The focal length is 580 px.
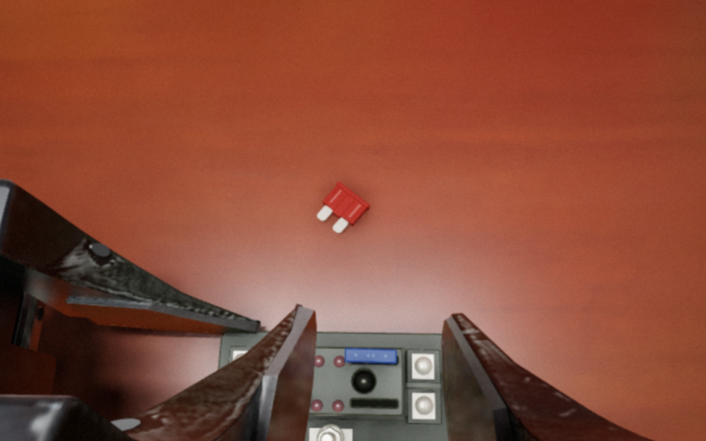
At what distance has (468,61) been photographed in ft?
0.974

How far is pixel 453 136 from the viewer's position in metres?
0.283

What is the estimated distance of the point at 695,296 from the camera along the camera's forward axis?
0.251 metres

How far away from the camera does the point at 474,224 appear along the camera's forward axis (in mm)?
267

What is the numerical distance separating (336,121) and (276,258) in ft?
0.249

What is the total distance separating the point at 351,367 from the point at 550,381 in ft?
0.284

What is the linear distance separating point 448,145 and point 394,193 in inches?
1.43

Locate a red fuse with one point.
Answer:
(345, 199)

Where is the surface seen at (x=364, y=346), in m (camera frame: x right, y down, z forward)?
(0.005, 0.053, 0.244)

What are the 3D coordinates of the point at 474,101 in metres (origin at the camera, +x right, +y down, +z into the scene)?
(0.061, -0.060, 0.289)

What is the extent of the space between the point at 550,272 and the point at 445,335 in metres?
0.132

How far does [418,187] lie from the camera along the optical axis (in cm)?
27.5

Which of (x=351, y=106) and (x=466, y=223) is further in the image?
(x=351, y=106)

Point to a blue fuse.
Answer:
(382, 358)

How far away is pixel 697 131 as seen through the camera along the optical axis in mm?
277

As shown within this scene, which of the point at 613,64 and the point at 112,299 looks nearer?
the point at 112,299

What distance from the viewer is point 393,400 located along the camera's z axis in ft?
0.715

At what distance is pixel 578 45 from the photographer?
11.69 inches
